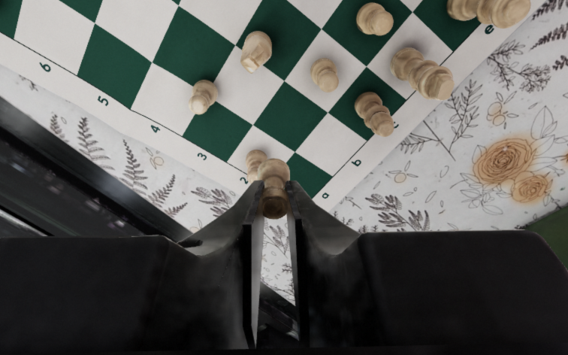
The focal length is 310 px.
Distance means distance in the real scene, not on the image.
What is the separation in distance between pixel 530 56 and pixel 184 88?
220mm

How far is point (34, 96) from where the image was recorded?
201mm

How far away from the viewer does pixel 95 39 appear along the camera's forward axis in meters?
0.181

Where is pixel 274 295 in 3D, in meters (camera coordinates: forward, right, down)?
(0.341, -0.011, 0.130)

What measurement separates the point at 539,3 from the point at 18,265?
0.830 feet

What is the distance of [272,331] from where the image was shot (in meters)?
0.353

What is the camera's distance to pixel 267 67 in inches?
7.64

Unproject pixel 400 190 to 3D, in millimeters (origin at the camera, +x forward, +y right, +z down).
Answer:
(254, 95, 11)

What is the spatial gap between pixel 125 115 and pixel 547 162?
314 millimetres

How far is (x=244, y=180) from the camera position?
24.0cm

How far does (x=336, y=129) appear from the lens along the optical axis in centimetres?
21.9

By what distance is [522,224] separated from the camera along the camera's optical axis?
0.278m

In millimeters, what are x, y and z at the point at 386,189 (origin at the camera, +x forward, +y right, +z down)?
(253, 83, 10)

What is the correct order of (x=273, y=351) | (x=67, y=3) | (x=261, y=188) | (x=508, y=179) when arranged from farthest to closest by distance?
(x=508, y=179) > (x=67, y=3) > (x=261, y=188) > (x=273, y=351)

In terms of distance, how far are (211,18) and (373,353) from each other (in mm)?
191

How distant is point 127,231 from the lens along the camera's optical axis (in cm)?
26.5

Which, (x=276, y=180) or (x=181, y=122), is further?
(x=181, y=122)

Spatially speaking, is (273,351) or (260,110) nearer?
(273,351)

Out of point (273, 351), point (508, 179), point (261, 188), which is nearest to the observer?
point (273, 351)

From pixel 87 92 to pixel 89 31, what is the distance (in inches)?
1.54

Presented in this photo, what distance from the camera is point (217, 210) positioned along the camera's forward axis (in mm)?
259

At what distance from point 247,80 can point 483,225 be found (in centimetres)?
23.9

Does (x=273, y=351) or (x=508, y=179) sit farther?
(x=508, y=179)
